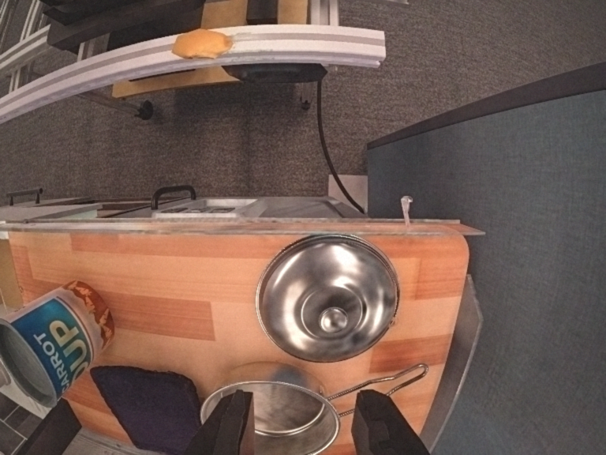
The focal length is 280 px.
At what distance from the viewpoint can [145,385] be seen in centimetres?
16.8

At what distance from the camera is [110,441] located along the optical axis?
0.192m

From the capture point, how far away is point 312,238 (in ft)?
0.518

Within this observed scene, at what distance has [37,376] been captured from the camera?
10.0 cm

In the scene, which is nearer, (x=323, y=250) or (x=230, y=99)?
(x=323, y=250)

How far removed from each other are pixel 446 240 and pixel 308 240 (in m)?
0.089

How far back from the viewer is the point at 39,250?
15.7 centimetres

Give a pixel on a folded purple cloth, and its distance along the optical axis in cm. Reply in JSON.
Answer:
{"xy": [137, 395], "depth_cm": 17.0}

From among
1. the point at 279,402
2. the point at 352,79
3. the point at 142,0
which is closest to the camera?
the point at 142,0

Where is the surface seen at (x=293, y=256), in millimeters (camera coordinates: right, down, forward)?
(-5, 16, 154)

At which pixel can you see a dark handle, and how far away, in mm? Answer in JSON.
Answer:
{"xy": [36, 192], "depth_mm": 476}

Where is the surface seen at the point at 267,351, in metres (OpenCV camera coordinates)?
(-0.024, 0.083, 0.172)

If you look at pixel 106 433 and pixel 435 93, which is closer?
pixel 106 433

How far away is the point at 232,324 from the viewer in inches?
6.63

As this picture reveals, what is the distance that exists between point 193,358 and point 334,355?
0.099m

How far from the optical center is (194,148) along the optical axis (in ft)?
2.129

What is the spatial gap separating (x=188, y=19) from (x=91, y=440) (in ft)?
2.115

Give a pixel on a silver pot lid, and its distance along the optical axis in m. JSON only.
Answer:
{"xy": [336, 316], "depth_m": 0.144}

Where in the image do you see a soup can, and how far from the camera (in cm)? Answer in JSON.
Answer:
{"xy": [83, 329], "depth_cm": 13.3}

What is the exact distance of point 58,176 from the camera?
2.115 ft

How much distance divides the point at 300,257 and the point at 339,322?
4.2 centimetres
